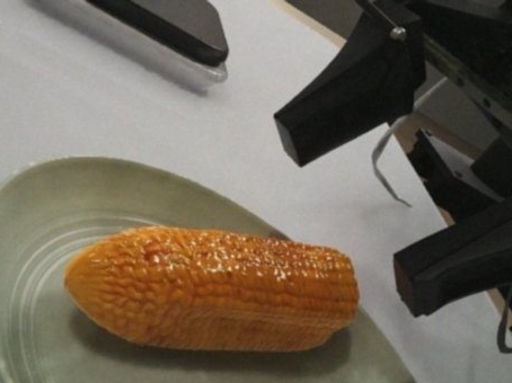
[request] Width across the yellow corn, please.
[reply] 44 millimetres.
